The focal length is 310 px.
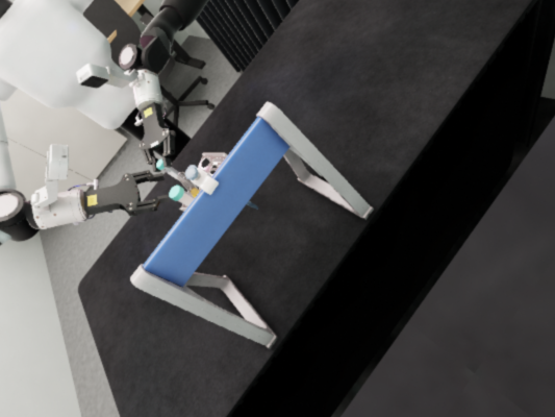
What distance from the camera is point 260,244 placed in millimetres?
654

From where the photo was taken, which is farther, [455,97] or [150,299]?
[150,299]

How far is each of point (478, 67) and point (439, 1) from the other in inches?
8.69

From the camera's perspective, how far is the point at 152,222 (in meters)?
0.85

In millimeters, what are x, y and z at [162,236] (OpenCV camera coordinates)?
(-311, 71, 805)

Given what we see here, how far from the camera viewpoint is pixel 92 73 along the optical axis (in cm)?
48.7

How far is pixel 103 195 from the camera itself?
1.788ft

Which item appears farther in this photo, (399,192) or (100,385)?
(100,385)

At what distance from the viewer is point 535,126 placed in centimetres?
126.3

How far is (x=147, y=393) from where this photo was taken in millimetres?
642

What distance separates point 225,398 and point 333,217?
0.38m

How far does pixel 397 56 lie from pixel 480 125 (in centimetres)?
24.4

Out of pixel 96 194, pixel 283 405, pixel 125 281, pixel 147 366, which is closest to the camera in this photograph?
pixel 96 194

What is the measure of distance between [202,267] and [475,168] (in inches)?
29.36

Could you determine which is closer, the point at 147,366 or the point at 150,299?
the point at 147,366

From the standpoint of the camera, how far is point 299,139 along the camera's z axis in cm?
43.8

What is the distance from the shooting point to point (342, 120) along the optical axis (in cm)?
68.1

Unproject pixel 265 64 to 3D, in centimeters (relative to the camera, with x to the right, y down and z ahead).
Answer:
(-4.1, -43.9, 89.2)

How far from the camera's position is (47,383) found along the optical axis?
1.73m

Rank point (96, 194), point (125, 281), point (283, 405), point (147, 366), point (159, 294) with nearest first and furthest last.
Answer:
point (159, 294), point (96, 194), point (147, 366), point (283, 405), point (125, 281)

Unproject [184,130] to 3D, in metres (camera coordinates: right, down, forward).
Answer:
(-0.758, -0.633, 2.364)

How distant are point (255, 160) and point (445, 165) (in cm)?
47.0

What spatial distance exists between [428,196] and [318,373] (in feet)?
1.59
